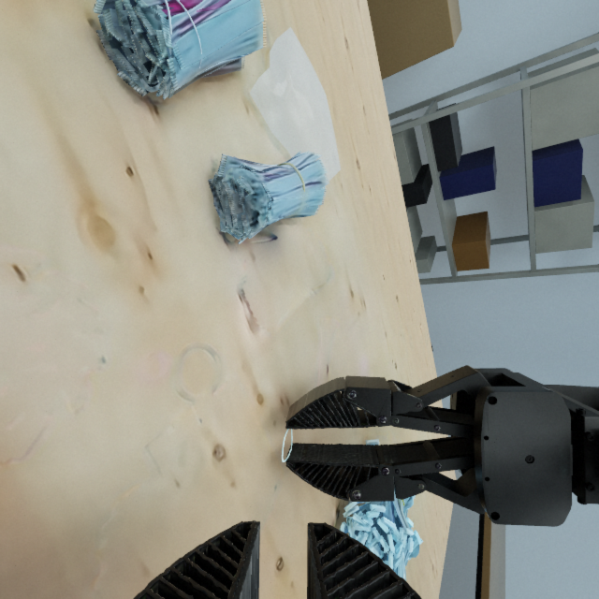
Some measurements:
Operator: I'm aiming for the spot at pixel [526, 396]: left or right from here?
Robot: right
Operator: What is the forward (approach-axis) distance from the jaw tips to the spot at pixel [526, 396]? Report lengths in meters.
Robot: 0.079 meters
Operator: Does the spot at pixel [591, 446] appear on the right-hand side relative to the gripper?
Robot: yes
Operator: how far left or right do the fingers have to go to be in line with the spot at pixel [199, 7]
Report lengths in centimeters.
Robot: 4.3 centimeters to the left
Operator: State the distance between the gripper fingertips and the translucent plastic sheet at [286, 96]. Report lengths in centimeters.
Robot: 27.2 centimeters
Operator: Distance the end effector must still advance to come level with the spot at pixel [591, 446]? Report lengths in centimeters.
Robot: 7.8 centimeters
